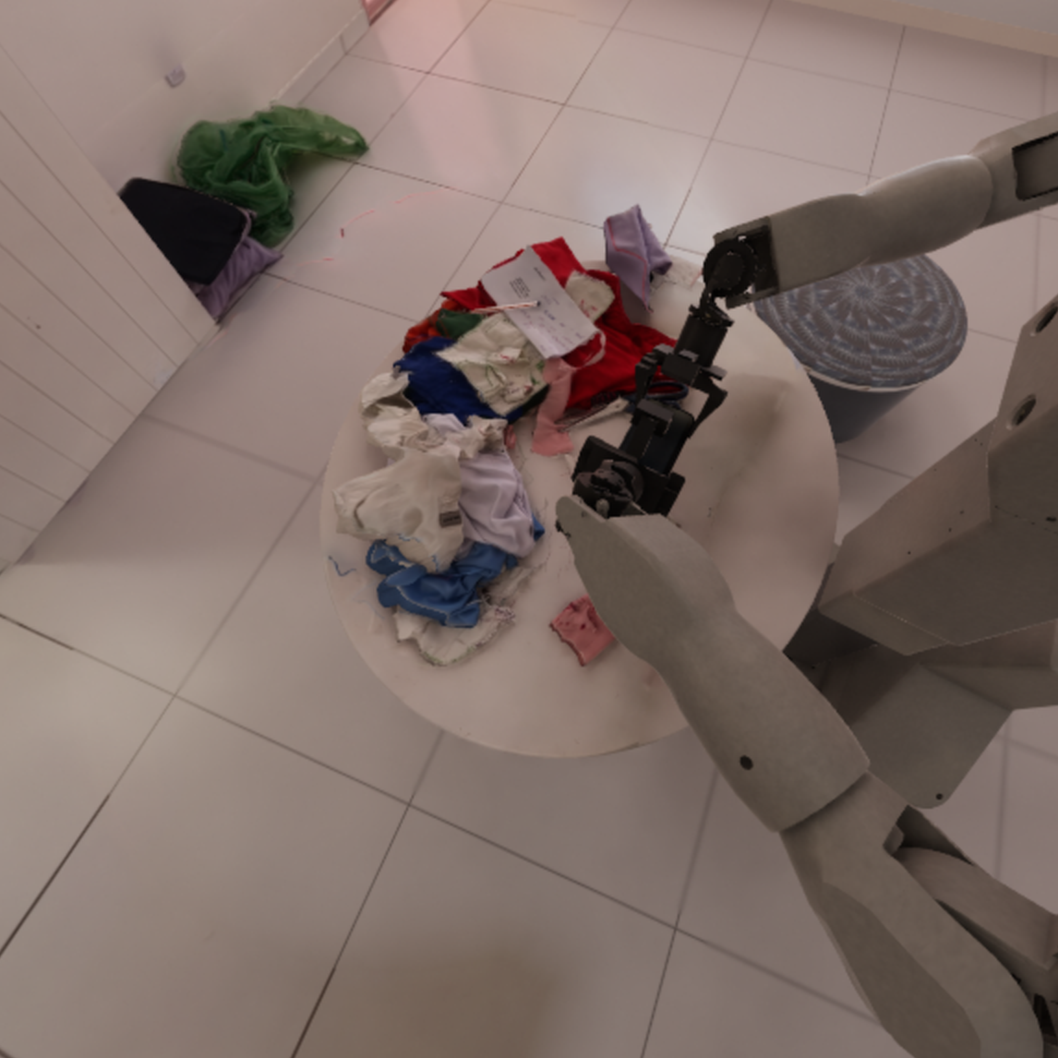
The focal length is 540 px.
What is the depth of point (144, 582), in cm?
147.2
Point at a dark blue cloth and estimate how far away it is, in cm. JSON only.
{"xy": [451, 396], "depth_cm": 84.6}
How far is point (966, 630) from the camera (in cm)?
70.9
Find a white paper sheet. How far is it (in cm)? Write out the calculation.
Position in the image: (504, 281)
Edge pixels: (516, 324), (561, 288)
Size in the image = sqrt((561 - 516)^2 + (324 - 288)^2) = 58 px
True size: about 10.4 cm
Depth = focal length * true size / size in the image = 540 * 10.4 / 58 = 96.8 cm
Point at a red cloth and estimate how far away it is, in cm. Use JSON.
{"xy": [623, 346], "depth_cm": 96.5}
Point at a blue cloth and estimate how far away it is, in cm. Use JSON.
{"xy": [440, 604], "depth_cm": 75.4}
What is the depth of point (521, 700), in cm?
75.0
